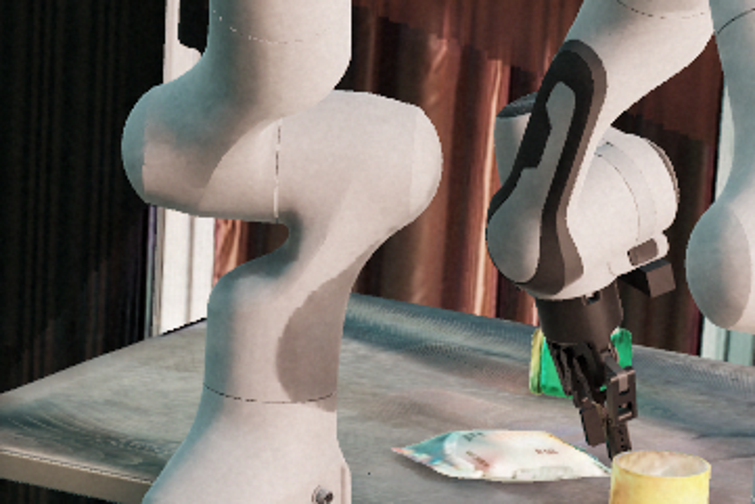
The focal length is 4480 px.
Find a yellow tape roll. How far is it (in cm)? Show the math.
Pixel: (641, 496)
Opposite edges: (610, 487), (708, 494)
Size in the image = √((708 − 610)² + (494 − 487)²) = 98 px
Real size ≈ 8.6 cm
Distance from the camera = focal length × real size / size in the image = 4480 × 8.6 / 98 = 393.1 cm
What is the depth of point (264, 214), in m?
3.60
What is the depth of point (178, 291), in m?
4.78
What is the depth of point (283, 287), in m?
3.60
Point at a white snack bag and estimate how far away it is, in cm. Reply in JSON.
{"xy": [482, 448], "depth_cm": 401.6}
